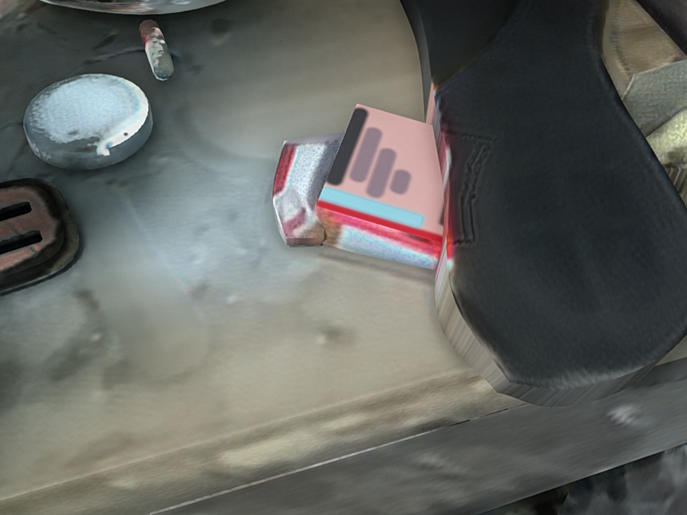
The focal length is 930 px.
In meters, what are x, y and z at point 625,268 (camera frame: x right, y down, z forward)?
(0.071, 0.003, 0.236)

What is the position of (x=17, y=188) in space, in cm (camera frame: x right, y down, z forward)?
(-9.6, -2.0, 27.4)

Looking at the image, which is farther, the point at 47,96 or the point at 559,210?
the point at 47,96

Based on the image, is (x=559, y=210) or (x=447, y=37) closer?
(x=559, y=210)

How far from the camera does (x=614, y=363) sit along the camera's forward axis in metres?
0.224

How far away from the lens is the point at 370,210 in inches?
10.14

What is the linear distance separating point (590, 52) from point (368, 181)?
0.096 meters

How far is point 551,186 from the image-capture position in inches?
9.88

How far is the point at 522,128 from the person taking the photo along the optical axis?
0.271m

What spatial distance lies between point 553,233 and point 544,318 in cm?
2.4

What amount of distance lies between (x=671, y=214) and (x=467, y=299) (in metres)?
0.061

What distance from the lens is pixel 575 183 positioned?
0.252m

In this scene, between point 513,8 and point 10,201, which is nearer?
point 10,201

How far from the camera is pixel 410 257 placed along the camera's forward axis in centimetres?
26.1

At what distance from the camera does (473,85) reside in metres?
0.286

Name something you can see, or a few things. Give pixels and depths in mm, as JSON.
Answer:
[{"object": "small cylinder", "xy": [161, 66], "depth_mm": 309}, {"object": "pink cigarette pack", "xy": [361, 196], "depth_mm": 260}, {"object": "white cap", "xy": [108, 122], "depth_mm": 288}]

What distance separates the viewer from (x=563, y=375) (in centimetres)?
22.5

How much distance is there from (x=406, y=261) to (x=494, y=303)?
3.7 cm
